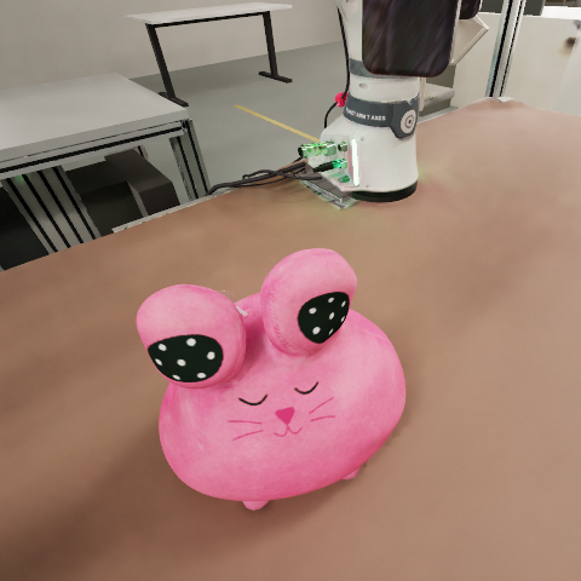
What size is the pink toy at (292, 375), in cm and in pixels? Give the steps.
Real size: about 18.1 cm
Edges: (159, 412), (393, 348)
Apparent size = sqrt((393 - 159)^2 + (412 - 348)^2) = 243 px
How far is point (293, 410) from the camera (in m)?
0.23
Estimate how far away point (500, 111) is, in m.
1.02
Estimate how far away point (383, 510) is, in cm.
29.3
